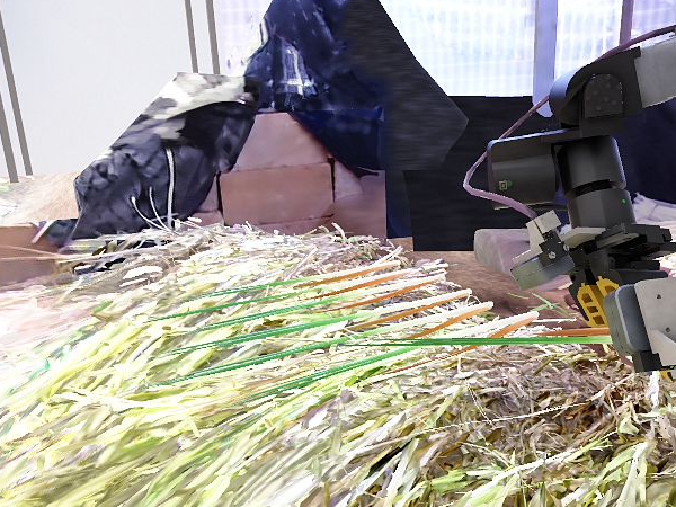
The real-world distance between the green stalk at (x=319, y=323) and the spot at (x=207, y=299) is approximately 24.2 centimeters.
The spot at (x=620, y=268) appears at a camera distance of 45.3 centimeters.
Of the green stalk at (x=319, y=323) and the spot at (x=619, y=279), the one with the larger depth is the green stalk at (x=319, y=323).
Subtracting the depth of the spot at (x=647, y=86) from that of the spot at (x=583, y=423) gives 10.1 centimeters.
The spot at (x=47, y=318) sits 123.2 centimeters from the camera.
